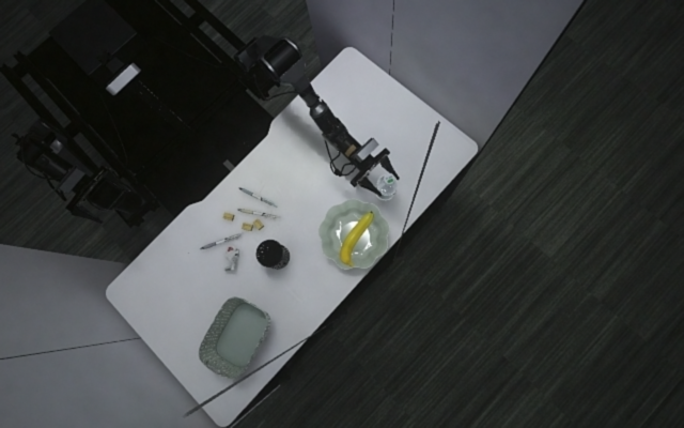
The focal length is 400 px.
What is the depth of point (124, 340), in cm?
122.2
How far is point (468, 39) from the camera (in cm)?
95.8
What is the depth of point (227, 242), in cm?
131.7
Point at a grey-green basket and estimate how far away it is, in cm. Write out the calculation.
Position in the image: (232, 336)
Edge pixels: (210, 325), (257, 351)
Size in the image = √((257 - 210)² + (351 - 325)²) = 54 px
Physical size ≈ 16.0 cm
Distance from the camera = focal length × physical size / size in the image = 400 × 16.0 / 54 = 118.5 cm
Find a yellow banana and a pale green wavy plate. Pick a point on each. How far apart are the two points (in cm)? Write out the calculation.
Yellow banana: at (362, 224), depth ≈ 124.5 cm
Pale green wavy plate: at (362, 258), depth ≈ 125.7 cm
Offset across the image ≈ 10.7 cm
Depth offset = 125.7 - 124.5 = 1.2 cm
Total distance = √(offset across the image² + depth offset²) = √(10.7² + 1.2²) = 10.8 cm
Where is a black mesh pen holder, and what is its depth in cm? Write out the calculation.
Position in the image: (279, 257)
Edge pixels: (266, 267), (278, 243)
Size in the image = √((278 - 266)² + (267 - 243)²) = 27 px
Physical size ≈ 8.5 cm
Distance from the camera = focal length × physical size / size in the image = 400 × 8.5 / 27 = 125.9 cm
